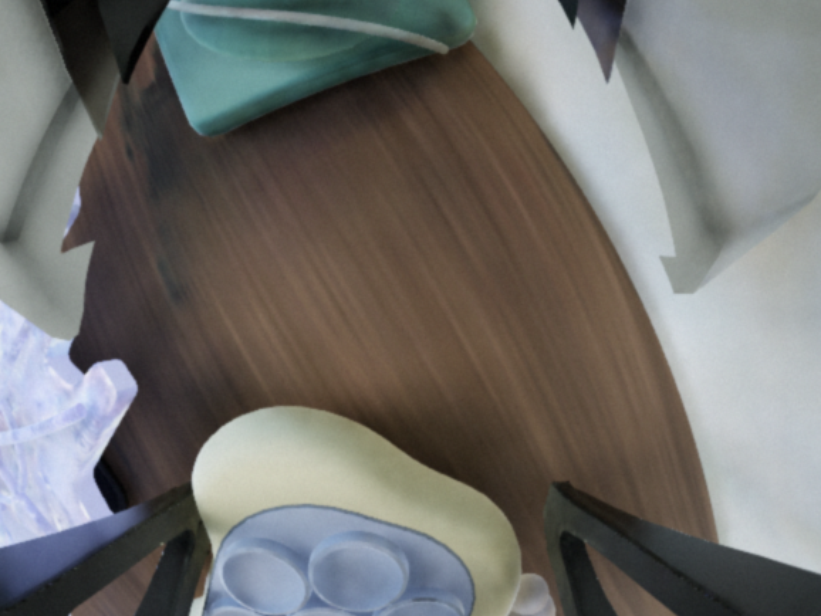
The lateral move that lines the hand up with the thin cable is 47 mm left.
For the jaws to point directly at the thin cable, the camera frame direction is up.
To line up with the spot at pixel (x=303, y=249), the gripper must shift left.
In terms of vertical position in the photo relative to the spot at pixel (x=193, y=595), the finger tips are further up.
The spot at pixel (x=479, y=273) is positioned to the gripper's right.
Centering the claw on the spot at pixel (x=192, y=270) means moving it 61 mm left and 56 mm up.
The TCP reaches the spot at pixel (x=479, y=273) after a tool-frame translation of 31 mm right, 54 mm up and 42 mm forward.
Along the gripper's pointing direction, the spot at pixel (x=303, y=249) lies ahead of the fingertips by 44 mm.
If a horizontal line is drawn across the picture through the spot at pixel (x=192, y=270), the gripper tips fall below it.
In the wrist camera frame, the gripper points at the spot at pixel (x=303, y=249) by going up.
